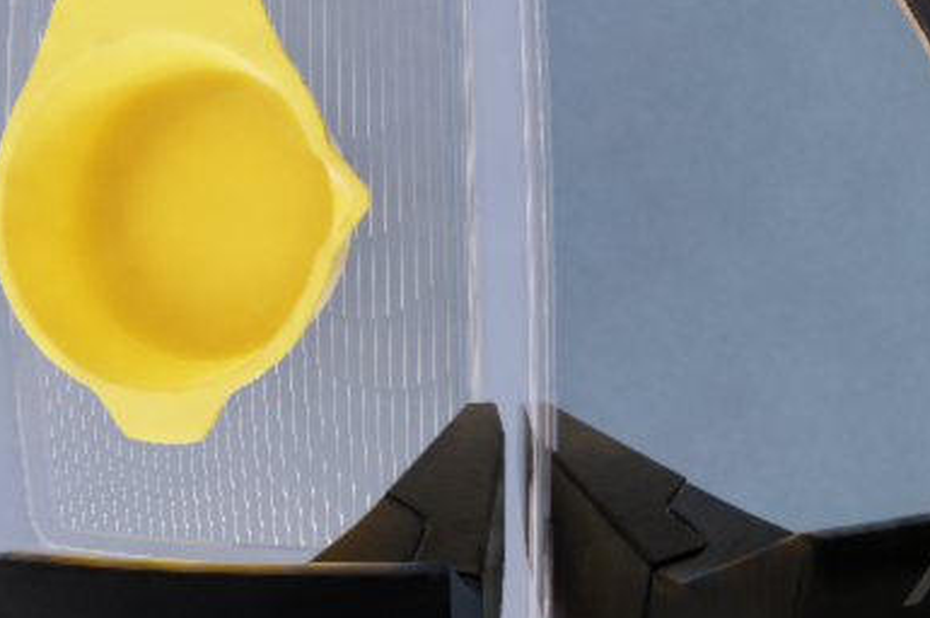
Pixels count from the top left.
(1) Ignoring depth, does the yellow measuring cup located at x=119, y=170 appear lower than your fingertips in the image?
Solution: No.
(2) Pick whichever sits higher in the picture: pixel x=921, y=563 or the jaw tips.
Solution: The jaw tips are higher in the picture.
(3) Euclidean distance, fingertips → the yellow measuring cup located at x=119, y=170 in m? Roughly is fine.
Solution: About 0.12 m straight-line.
